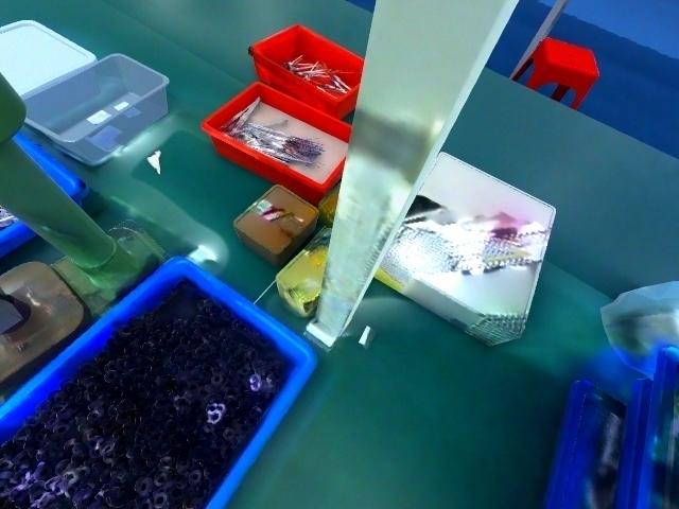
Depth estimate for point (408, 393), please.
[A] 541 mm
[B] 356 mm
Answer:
B
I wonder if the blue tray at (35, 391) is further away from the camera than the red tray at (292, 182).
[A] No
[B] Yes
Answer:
A
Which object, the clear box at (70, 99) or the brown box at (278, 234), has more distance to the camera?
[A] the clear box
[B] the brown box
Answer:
A
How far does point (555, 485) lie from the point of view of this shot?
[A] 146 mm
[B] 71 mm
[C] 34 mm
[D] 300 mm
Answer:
D
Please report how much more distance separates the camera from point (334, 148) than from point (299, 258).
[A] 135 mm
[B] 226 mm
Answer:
A
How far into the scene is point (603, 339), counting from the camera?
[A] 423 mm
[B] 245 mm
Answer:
A
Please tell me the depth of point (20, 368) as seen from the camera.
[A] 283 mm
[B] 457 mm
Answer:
A
